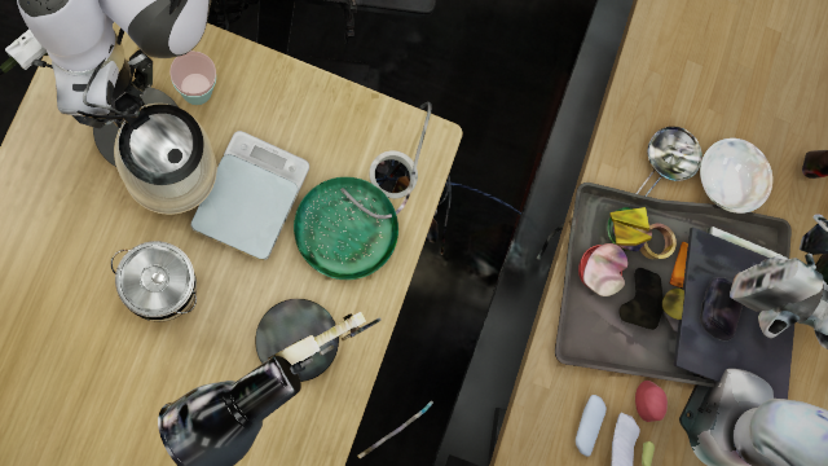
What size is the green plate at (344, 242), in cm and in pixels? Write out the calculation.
True span ≈ 19.1 cm
Edges: (294, 227), (398, 227)
Span in pixels = 398 − 294 = 104 px
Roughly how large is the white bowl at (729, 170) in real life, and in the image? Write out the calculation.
True span ≈ 15.5 cm
Edges: (736, 138), (736, 211)
Span in pixels = 211 − 138 = 73 px
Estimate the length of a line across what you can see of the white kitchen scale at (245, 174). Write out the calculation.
True span ≈ 20.3 cm
Edges: (227, 245), (273, 144)
Span in pixels = √((273 − 227)² + (245 − 144)²) = 111 px
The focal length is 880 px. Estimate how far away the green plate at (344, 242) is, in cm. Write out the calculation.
Depth = focal length × true span ÷ span in pixels = 880 × 19.1 ÷ 104 = 161.6 cm
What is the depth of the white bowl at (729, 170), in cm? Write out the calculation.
Depth = focal length × true span ÷ span in pixels = 880 × 15.5 ÷ 73 = 186.8 cm
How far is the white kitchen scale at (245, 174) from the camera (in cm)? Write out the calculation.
Depth = focal length × true span ÷ span in pixels = 880 × 20.3 ÷ 111 = 160.9 cm
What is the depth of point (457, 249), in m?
2.42
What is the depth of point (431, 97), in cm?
247.5
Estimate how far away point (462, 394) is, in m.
2.28
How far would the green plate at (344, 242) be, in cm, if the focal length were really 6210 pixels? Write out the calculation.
Depth = focal length × true span ÷ span in pixels = 6210 × 19.1 ÷ 104 = 1140.5 cm
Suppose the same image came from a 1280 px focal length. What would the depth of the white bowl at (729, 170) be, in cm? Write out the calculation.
Depth = focal length × true span ÷ span in pixels = 1280 × 15.5 ÷ 73 = 271.8 cm
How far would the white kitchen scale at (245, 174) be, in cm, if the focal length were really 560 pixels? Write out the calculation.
Depth = focal length × true span ÷ span in pixels = 560 × 20.3 ÷ 111 = 102.4 cm
